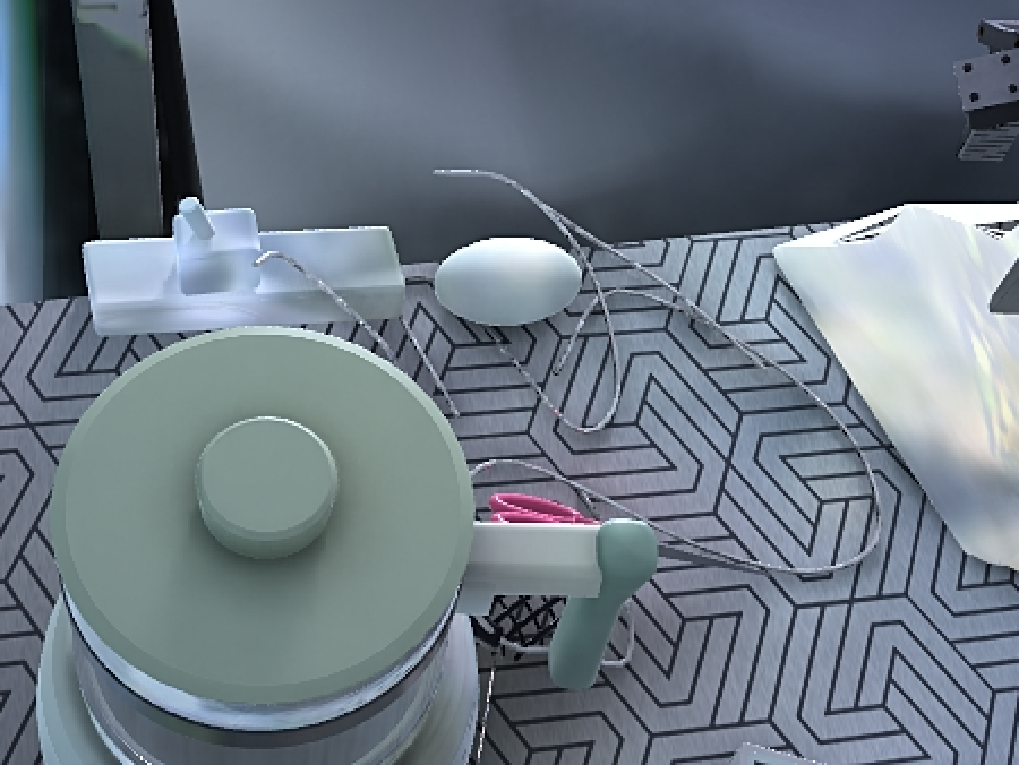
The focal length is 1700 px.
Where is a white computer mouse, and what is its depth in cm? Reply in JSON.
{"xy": [494, 297], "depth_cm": 86.9}
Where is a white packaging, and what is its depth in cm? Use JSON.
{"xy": [934, 354], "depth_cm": 90.1}
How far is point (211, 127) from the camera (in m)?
1.223
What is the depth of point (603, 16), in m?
1.259
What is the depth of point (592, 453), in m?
0.858
